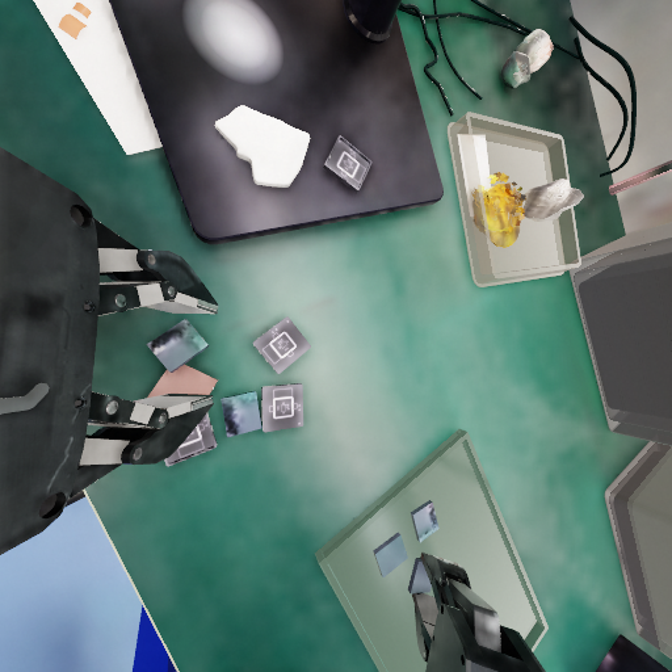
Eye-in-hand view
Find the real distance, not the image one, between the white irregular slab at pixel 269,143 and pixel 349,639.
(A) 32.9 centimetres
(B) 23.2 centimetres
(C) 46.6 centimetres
(C) 46.6 centimetres
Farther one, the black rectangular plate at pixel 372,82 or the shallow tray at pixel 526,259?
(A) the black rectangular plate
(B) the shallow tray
(B) the shallow tray
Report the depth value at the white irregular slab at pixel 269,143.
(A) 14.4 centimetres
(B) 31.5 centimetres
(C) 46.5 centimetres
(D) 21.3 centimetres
(D) 21.3 centimetres
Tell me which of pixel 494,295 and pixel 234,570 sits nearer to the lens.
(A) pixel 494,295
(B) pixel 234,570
(B) pixel 234,570
